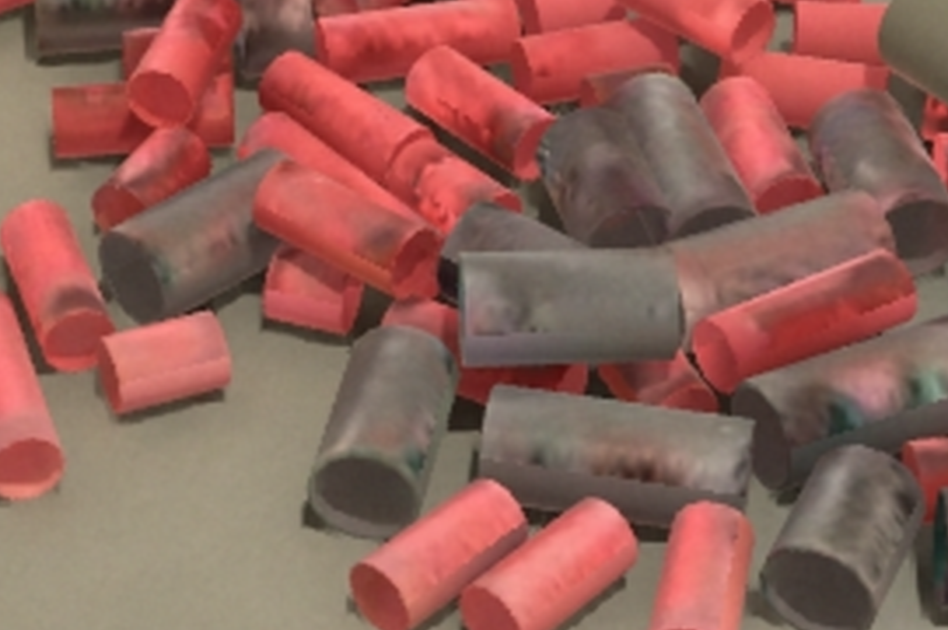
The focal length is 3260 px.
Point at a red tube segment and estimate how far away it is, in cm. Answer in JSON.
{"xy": [390, 579], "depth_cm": 30.4}
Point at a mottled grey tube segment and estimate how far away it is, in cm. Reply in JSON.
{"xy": [641, 467], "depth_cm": 31.4}
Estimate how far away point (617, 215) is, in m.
0.344
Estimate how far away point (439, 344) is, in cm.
32.9
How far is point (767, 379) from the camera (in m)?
0.321
